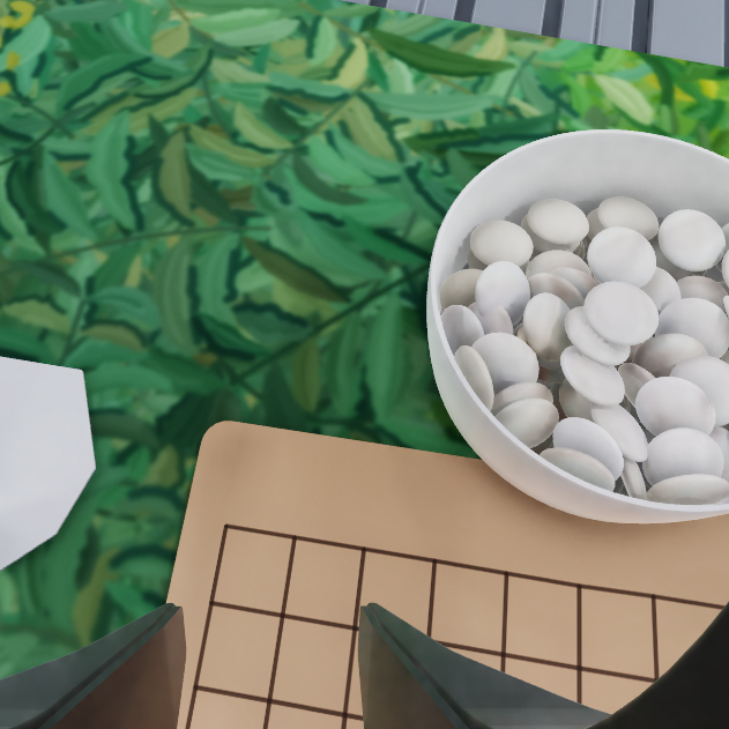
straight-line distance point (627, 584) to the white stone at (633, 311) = 8.7 centimeters
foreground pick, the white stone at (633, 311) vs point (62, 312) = The white stone at (633, 311)
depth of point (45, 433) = 26.7 centimeters
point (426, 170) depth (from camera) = 32.0 centimeters
